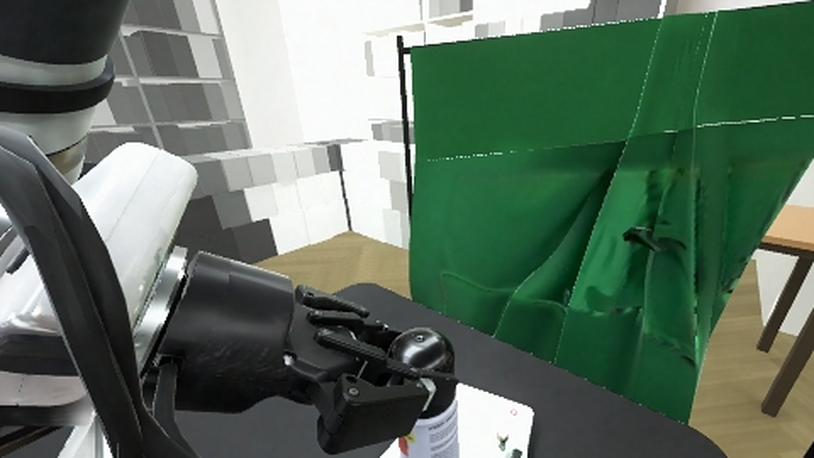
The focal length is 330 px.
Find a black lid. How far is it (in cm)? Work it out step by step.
Location: (436, 358)
Edge pixels: (393, 341), (454, 354)
Apparent size = sqrt((454 - 393)^2 + (354 - 341)^2) = 62 px
Real size: about 4.6 cm
Depth = focal length * real size / apparent size = 330 * 4.6 / 62 = 24.5 cm
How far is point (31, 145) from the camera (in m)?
0.064
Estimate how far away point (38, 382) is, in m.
0.105
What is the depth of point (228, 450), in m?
0.398
